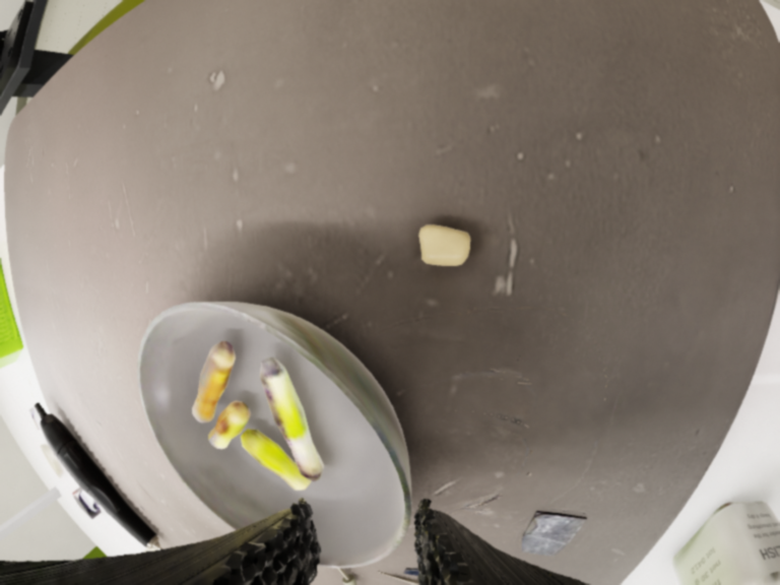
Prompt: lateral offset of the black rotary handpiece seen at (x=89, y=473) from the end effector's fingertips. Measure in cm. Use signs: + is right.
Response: -25.8

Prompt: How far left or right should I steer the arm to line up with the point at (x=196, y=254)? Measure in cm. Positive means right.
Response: -5.9

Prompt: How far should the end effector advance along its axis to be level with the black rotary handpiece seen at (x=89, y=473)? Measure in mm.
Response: 125

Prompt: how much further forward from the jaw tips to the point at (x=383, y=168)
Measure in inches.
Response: 0.3

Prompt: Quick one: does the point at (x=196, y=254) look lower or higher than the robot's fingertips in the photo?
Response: higher

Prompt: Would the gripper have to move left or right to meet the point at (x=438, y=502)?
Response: right

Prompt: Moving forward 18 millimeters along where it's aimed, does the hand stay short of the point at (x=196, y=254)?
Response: yes

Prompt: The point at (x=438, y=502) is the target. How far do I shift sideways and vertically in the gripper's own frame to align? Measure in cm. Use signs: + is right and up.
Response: 2.1, -1.3

